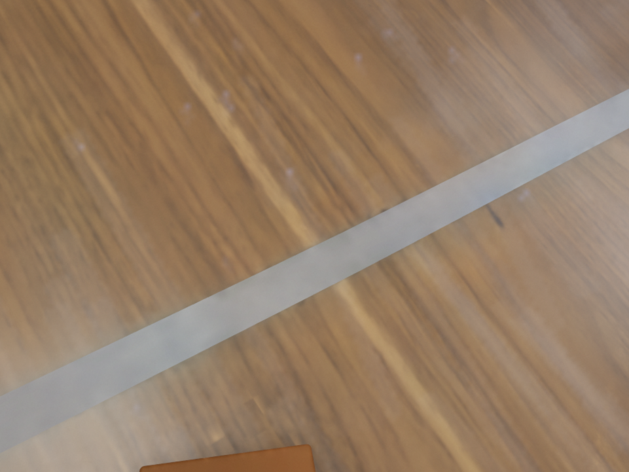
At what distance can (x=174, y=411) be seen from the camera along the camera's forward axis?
270mm

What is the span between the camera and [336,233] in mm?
320

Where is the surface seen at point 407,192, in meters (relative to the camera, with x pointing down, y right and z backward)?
(-0.020, 0.042, -0.338)

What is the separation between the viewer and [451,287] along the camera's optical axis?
31.7cm

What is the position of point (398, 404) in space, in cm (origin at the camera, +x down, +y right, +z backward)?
(6.5, 3.2, -28.6)

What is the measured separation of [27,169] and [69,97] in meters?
0.043

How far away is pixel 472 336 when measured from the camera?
0.306 m

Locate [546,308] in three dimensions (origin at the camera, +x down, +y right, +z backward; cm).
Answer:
(3.1, 9.9, -31.9)

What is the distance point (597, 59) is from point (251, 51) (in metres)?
0.187

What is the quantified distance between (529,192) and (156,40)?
19.2cm

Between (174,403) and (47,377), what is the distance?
4.7 cm

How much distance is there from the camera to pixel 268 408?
27.7cm

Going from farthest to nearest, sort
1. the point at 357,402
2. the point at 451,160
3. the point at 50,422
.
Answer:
the point at 451,160 → the point at 357,402 → the point at 50,422

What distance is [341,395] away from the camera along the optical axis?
28.4 centimetres

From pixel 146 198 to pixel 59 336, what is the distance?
0.070 meters

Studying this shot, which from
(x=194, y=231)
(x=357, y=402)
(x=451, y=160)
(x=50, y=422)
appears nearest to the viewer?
(x=50, y=422)

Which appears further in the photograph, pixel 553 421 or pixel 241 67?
pixel 241 67

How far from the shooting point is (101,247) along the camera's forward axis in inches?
11.73

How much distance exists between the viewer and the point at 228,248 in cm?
30.8

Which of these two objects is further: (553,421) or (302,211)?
(302,211)

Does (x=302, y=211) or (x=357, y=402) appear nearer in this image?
(x=357, y=402)

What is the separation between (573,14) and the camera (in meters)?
0.419

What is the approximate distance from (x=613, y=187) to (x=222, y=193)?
7.37 inches
